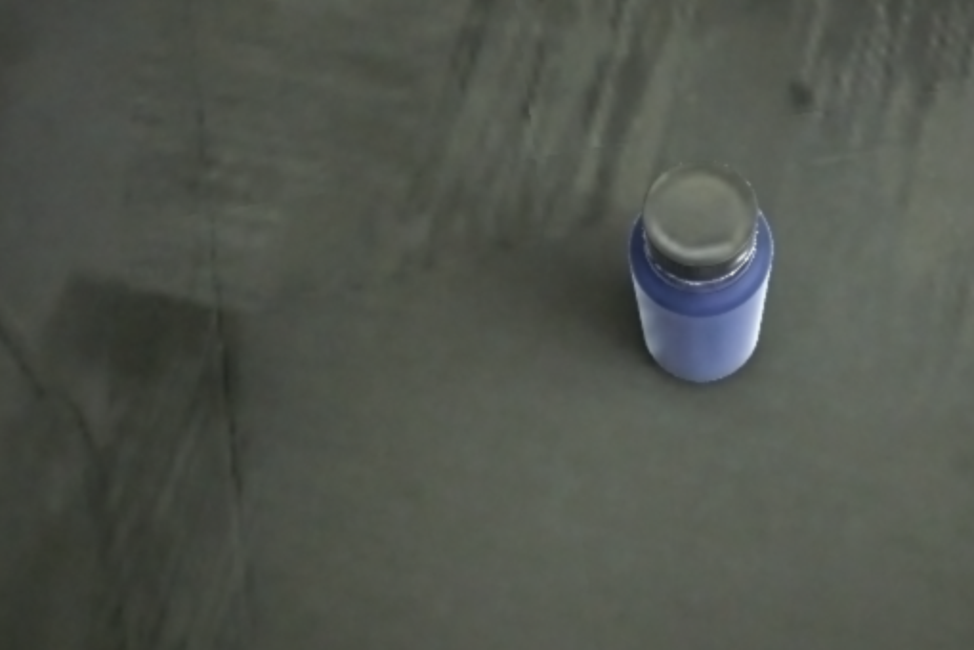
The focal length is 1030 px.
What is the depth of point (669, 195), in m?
0.596
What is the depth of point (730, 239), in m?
0.585
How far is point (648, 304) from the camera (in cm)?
66.1
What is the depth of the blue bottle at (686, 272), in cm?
63.3
